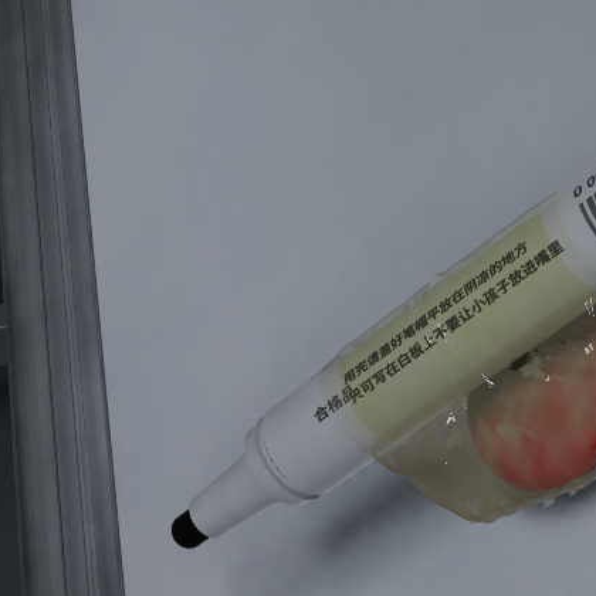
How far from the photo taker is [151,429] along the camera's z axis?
1.684 ft

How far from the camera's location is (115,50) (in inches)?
22.74

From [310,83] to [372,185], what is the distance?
0.035 m

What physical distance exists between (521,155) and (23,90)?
15.3 cm

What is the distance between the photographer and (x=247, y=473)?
437 mm

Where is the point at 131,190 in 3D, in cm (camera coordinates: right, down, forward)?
(-3.1, -2.0, 55.1)

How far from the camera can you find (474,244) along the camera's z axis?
1.530 feet

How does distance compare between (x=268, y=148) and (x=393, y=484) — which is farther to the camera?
(x=268, y=148)

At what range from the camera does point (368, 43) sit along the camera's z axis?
51.3 cm

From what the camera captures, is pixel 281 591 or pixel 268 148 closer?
pixel 281 591

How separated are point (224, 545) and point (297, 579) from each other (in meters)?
0.022

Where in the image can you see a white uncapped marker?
[508, 335]

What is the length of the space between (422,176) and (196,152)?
68 millimetres

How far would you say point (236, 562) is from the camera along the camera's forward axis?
47.9cm

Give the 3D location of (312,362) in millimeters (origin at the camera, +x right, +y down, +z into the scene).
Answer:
(2, 11, 486)

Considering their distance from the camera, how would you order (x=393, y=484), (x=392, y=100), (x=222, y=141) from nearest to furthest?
(x=393, y=484) < (x=392, y=100) < (x=222, y=141)

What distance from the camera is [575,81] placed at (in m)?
0.465

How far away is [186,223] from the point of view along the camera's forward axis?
0.532 meters
